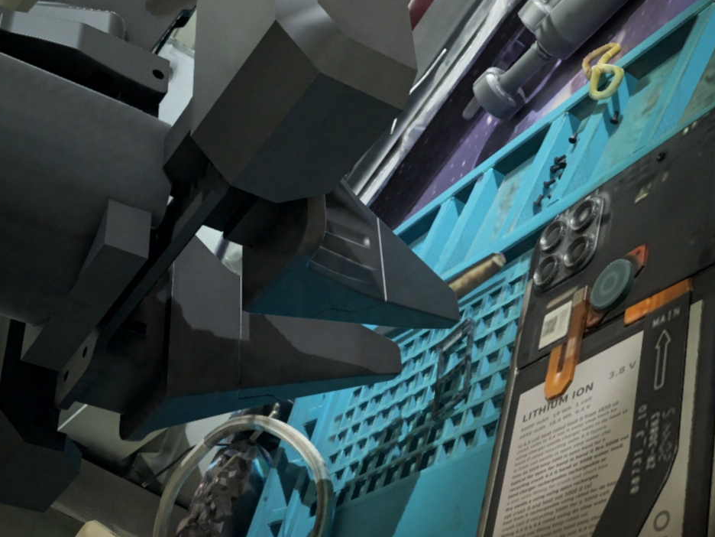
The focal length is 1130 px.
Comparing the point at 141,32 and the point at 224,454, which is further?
the point at 224,454

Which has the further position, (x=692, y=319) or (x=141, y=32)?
(x=141, y=32)

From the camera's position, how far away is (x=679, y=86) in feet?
0.927

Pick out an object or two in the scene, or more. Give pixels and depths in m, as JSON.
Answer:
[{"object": "sim card tray", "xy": [463, 331], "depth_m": 0.321}, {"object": "open black phone", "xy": [648, 323], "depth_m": 0.227}]

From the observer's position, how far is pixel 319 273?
0.822 ft

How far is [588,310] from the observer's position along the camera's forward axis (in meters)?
0.253

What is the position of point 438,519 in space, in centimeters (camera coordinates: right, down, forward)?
(2.0, 6.2, 28.1)

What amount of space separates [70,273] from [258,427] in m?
0.157

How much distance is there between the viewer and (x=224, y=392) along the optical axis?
11.31 inches

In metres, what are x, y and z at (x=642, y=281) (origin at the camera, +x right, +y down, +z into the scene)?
(0.060, 0.003, 0.239)

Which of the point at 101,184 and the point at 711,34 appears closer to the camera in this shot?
the point at 101,184

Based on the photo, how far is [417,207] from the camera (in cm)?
42.9

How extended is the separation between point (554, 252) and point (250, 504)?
163 millimetres

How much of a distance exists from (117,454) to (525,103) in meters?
0.218

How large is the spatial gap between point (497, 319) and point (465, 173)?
0.104 metres

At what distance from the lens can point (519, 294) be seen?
1.006 feet

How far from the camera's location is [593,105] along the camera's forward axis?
1.073ft

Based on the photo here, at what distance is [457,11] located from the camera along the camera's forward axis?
46.7 cm
